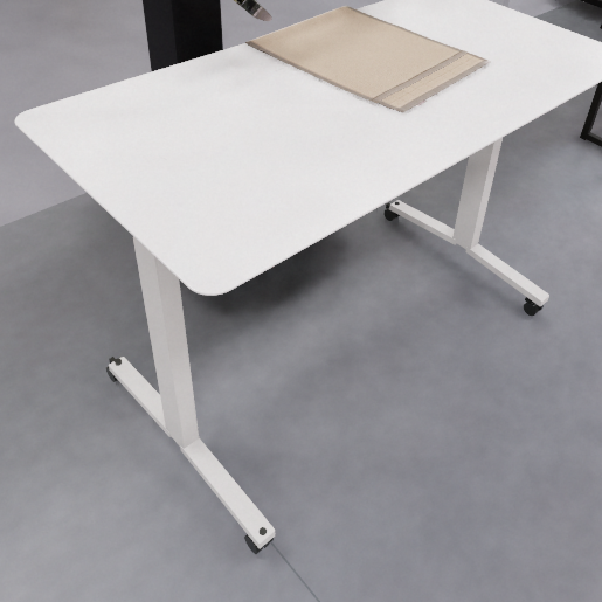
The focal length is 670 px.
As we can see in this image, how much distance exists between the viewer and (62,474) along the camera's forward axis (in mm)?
1596

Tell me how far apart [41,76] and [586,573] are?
2.693 m

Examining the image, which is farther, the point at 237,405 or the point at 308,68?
the point at 237,405

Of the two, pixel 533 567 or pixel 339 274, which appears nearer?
pixel 533 567

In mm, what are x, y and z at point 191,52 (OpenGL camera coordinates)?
(-302, 689, -1808)

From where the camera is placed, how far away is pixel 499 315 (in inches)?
77.18

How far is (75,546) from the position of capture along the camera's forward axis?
1486 mm

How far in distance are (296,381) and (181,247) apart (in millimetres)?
893

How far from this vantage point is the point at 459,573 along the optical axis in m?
1.454

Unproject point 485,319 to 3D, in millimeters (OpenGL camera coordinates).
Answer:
(538, -49, -1946)

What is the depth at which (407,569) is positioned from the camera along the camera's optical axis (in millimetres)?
1458

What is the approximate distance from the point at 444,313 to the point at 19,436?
1136mm

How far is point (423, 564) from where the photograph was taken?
146.7 centimetres

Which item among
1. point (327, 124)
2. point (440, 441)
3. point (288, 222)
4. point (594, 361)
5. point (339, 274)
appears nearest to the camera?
point (288, 222)

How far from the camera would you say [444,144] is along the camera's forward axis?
3.771ft

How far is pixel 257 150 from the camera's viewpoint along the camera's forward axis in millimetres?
1124

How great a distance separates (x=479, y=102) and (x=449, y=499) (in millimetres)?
880
